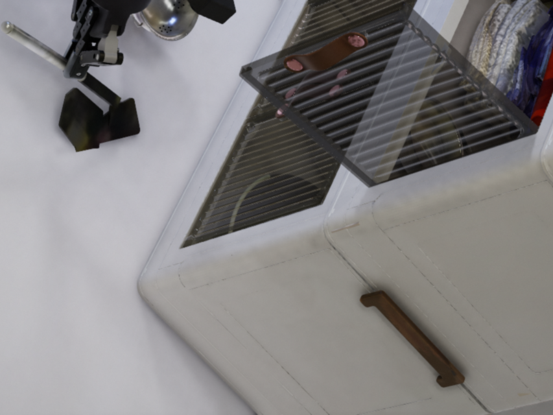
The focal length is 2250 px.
[request] Does the point at (130,18) or the point at (520,244) sit farther from the camera?
A. the point at (520,244) B. the point at (130,18)
[reply] B. the point at (130,18)
[request] Roughly how far is the point at (193,414) from the point at (78,397) in the actual scene?
A. 0.08 metres B. 0.56 metres C. 0.16 metres D. 0.29 metres
[reply] C. 0.16 metres
[request] How far back from the lens is the point at (194,212)?
A. 2.35 metres B. 1.24 metres
[reply] A. 2.35 metres
